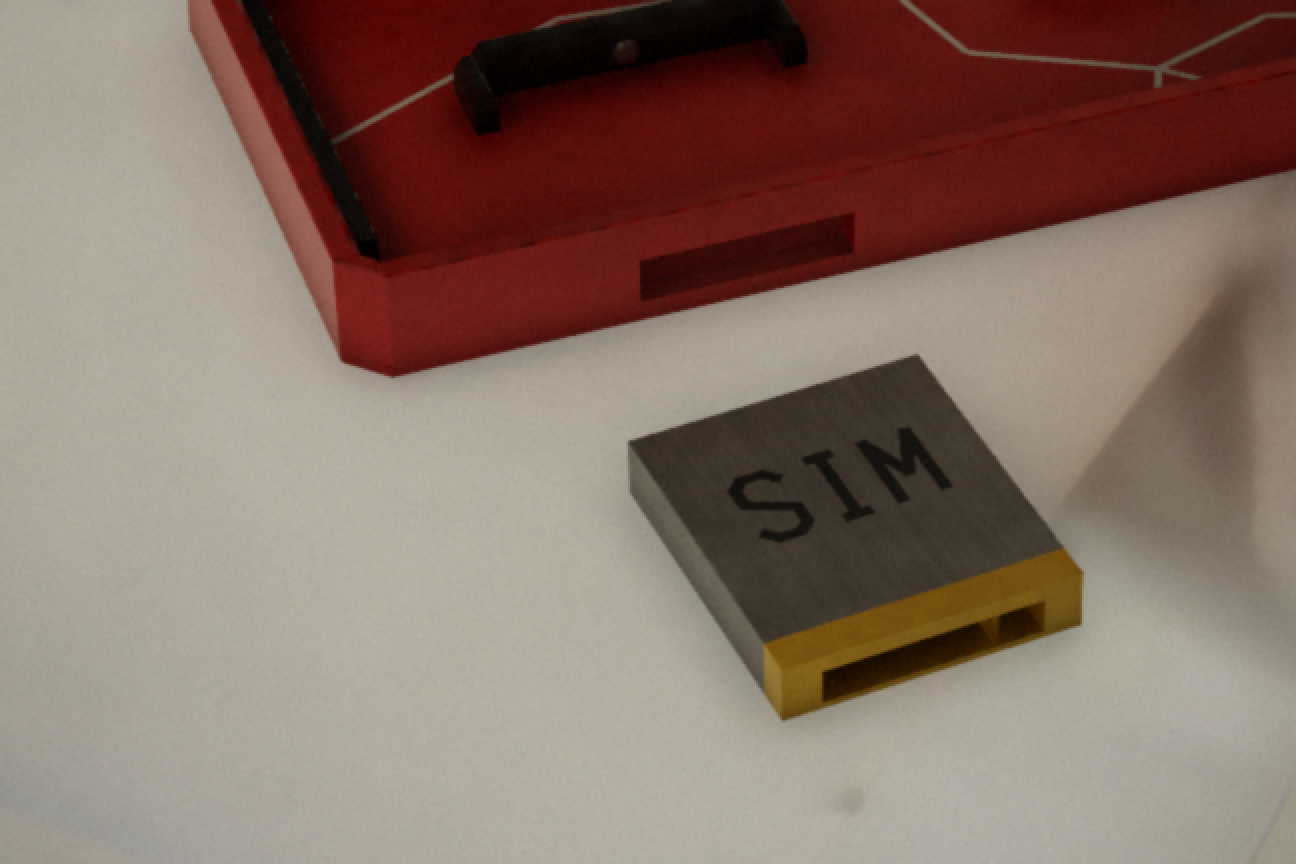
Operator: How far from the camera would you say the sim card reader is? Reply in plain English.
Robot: Along the camera's viewing axis, the sim card reader is 58 centimeters out.
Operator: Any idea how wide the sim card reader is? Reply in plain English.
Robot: For the sim card reader, the width is 4 centimeters.
